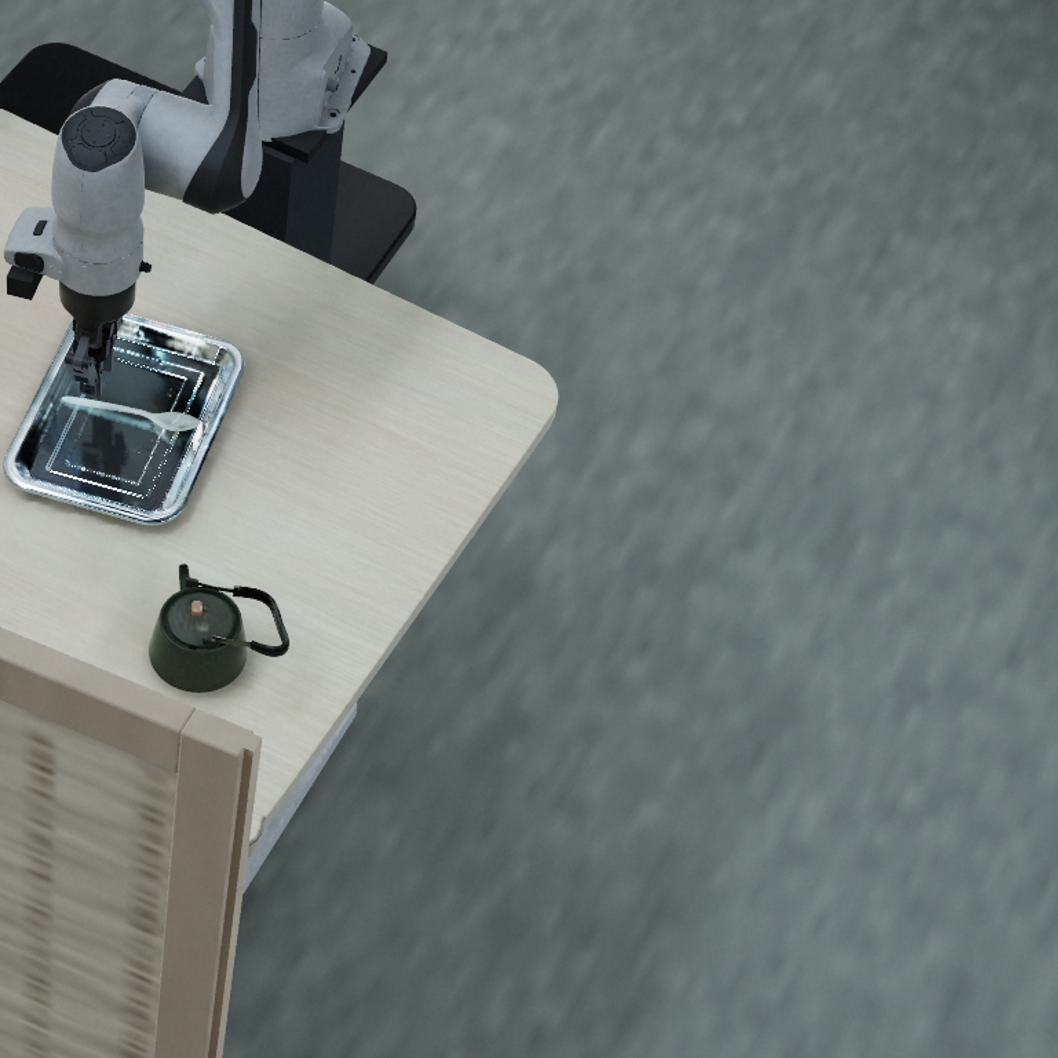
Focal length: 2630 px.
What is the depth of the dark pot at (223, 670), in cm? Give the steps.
Physical span ≈ 10.9 cm
Edges: (202, 692), (239, 585)
Apparent span = √((239 - 202)² + (692 - 585)²) = 113 px
Depth = focal length × physical span / apparent span = 2630 × 10.9 / 113 = 253.7 cm
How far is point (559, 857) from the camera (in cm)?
332.8
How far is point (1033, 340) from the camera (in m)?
4.000
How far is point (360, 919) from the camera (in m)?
3.236
